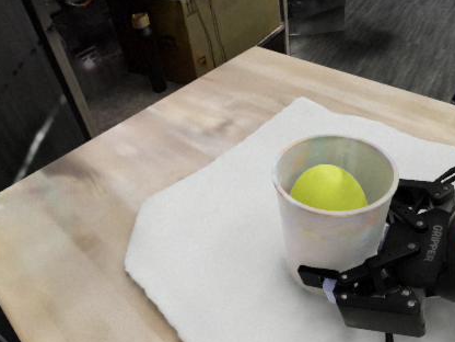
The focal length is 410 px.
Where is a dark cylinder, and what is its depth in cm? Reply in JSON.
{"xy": [142, 33], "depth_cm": 115.5}
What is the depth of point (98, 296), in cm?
42.8
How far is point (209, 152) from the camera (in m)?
0.582
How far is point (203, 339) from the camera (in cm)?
36.3
